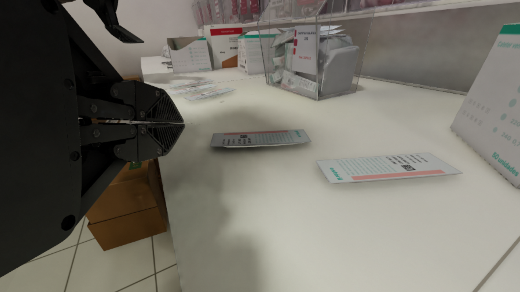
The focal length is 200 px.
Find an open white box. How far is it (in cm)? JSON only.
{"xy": [189, 51], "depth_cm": 73.8}
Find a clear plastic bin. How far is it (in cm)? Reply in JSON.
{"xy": [326, 45], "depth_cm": 35.4}
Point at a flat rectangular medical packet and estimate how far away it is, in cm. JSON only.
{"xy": [418, 169], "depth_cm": 18.5}
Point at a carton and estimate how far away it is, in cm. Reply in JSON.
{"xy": [138, 229], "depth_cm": 132.9}
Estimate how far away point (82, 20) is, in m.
1.280
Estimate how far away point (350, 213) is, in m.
0.154
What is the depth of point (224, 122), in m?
0.324
